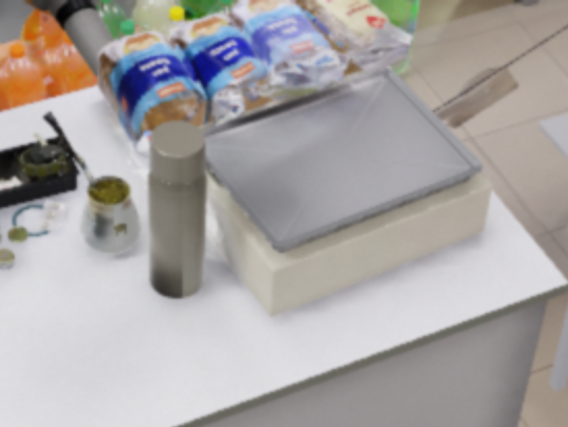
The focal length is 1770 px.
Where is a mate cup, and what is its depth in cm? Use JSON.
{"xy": [106, 224], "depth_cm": 232.6}
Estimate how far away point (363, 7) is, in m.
2.600
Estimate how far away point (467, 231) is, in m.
2.439
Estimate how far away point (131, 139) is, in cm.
247.9
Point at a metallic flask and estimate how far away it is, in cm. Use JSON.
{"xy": [177, 224], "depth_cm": 222.5}
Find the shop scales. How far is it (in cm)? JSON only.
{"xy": [334, 255], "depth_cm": 230.5}
